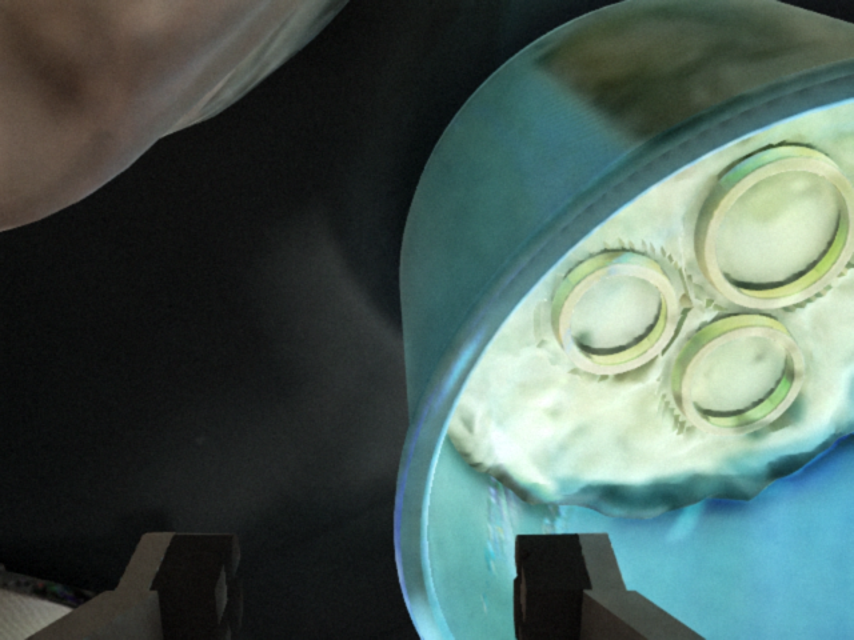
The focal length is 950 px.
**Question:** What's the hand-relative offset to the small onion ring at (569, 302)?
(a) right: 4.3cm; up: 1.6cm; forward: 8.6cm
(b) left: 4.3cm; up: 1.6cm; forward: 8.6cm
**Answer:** (a) right: 4.3cm; up: 1.6cm; forward: 8.6cm

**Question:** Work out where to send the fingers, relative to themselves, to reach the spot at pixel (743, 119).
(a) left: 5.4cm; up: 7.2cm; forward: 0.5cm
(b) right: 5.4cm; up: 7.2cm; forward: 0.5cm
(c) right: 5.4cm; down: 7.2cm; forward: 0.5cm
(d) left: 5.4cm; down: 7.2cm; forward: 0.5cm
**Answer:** (b) right: 5.4cm; up: 7.2cm; forward: 0.5cm

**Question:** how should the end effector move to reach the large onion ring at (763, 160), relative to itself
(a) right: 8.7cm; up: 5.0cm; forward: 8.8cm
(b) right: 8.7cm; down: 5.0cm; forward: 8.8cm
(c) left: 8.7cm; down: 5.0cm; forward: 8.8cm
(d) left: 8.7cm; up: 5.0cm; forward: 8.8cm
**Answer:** (a) right: 8.7cm; up: 5.0cm; forward: 8.8cm

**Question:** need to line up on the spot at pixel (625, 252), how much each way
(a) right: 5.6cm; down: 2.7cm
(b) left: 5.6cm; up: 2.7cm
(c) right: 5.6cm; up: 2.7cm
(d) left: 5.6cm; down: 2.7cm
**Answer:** (c) right: 5.6cm; up: 2.7cm

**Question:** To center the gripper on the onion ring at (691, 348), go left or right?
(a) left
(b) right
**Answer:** (b) right

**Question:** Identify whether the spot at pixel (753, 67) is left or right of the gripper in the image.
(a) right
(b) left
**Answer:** (a) right

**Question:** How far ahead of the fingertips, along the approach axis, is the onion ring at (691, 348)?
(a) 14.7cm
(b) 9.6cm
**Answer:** (b) 9.6cm

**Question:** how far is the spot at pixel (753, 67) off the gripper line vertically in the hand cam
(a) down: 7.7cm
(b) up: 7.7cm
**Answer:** (b) up: 7.7cm

